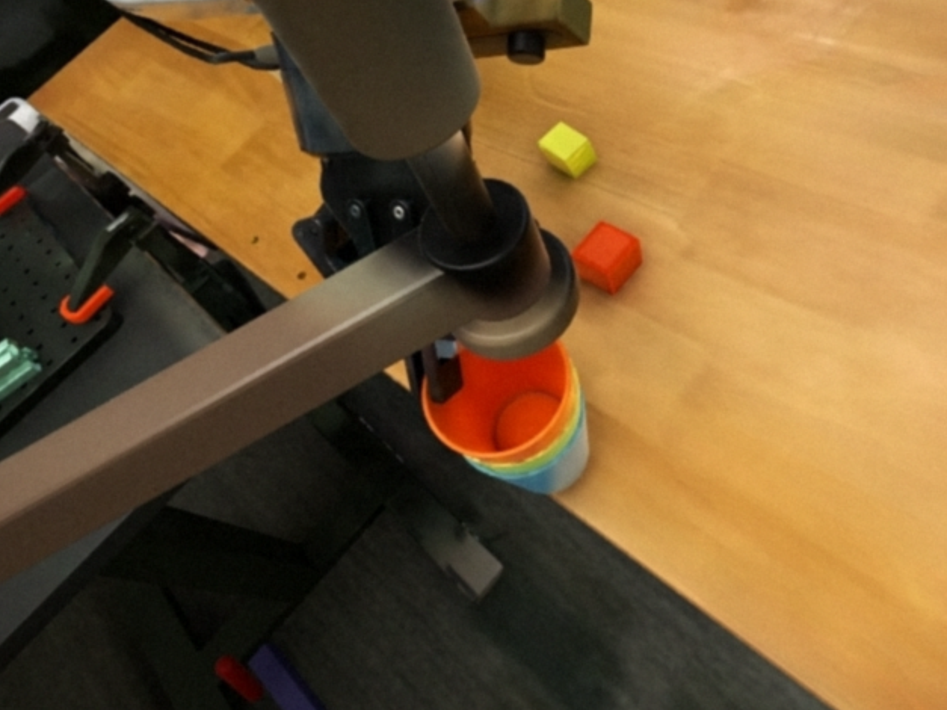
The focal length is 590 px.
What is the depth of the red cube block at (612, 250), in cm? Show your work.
Real size ≈ 4.6 cm
Edges: (587, 280), (628, 233)
Size in pixels = sqrt((628 - 587)^2 + (280 - 233)^2) = 62 px
Depth = focal length * real size / size in pixels = 590 * 4.6 / 62 = 43.8 cm
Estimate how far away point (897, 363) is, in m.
0.372
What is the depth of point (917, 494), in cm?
33.8
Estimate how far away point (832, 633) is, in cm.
31.9
